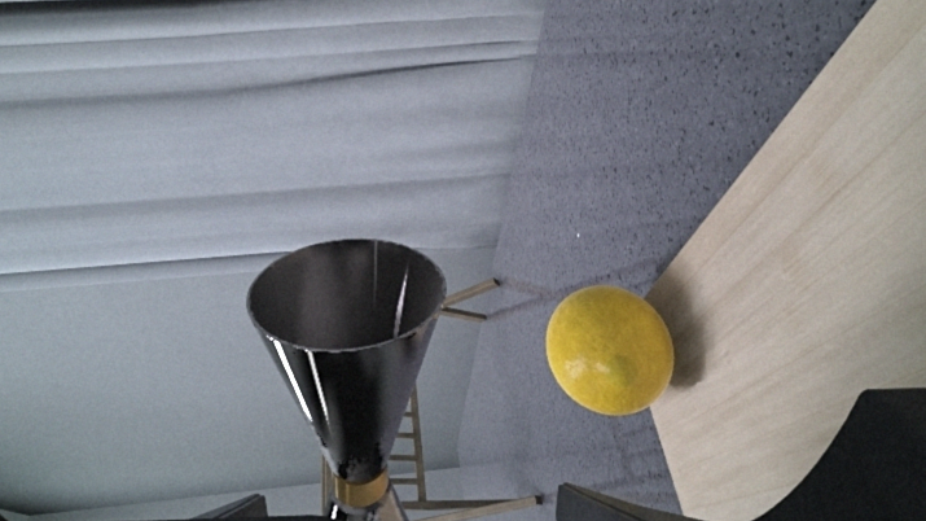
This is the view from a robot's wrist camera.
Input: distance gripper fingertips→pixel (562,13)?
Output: 44.4 centimeters.
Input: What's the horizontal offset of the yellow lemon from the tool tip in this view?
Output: Right by 10.6 centimeters.
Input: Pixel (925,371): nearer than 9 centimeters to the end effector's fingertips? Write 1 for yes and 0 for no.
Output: 0
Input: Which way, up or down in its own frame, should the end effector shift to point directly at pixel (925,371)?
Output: Up.
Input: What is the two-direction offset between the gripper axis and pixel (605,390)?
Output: Right by 9.4 centimeters, then down by 6.4 centimeters.
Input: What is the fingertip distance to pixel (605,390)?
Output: 16.0 centimeters.
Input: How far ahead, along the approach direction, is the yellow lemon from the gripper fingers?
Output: 11.6 centimeters.
